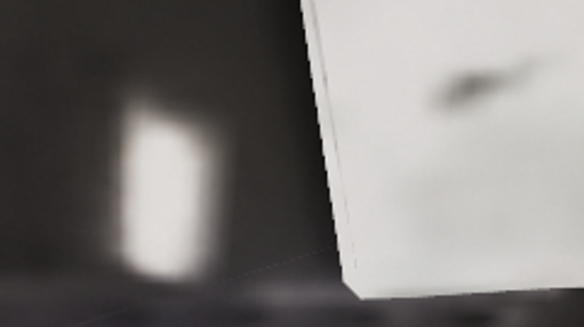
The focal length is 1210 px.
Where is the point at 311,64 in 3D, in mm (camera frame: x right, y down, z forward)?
(3, -17, 205)

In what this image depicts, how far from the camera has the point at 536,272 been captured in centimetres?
24.9

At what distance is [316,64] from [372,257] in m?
0.05

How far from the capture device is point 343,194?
0.751ft

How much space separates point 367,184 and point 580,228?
46mm

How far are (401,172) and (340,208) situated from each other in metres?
0.01

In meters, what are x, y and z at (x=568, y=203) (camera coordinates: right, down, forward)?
(0.054, 0.008, 0.234)

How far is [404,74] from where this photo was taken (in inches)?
8.10

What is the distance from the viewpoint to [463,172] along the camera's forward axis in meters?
0.23

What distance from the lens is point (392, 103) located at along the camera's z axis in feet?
0.69

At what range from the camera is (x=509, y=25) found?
0.653ft

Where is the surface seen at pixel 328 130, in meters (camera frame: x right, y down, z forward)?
(0.007, -0.006, 0.217)

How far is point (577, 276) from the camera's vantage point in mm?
251

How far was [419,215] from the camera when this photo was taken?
0.766ft

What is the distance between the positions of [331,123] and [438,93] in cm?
2.0

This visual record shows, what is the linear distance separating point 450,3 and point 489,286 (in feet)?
0.26

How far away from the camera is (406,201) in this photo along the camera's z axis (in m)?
0.23

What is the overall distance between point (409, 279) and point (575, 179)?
0.04 metres
